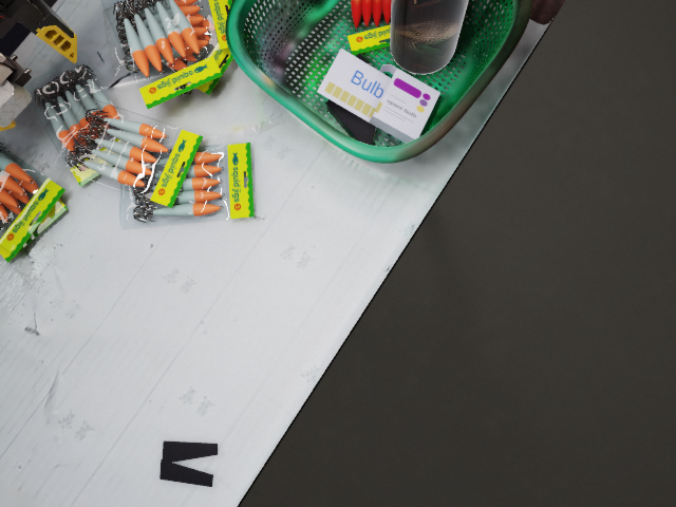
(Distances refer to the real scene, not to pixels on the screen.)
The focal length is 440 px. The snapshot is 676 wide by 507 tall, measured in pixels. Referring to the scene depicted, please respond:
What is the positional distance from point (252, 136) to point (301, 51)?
0.13 metres

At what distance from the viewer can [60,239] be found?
1.802 feet

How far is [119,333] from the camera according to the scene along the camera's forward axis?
1.721ft

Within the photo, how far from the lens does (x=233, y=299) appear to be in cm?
52.5

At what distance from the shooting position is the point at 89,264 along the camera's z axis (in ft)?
1.78

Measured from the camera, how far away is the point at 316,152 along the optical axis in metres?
0.55

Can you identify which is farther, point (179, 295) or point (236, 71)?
point (236, 71)

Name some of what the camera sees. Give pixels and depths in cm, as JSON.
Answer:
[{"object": "green plastic basket", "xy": [452, 98], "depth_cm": 54.6}, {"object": "bagged jig pack", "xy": [165, 72], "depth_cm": 52.2}]

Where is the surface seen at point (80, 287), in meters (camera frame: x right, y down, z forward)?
(-0.313, 0.042, 0.537)

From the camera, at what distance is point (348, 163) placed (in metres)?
0.55

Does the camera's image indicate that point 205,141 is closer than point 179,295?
No

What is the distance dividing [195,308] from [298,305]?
0.12 m

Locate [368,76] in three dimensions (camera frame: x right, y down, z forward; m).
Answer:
(0.037, -0.216, 0.538)

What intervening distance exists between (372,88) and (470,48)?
142 millimetres

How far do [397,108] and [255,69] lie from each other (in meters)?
0.17

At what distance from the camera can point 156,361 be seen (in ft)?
1.69

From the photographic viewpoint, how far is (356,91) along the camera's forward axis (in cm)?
53.3

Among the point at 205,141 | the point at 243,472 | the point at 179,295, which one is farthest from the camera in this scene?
the point at 205,141
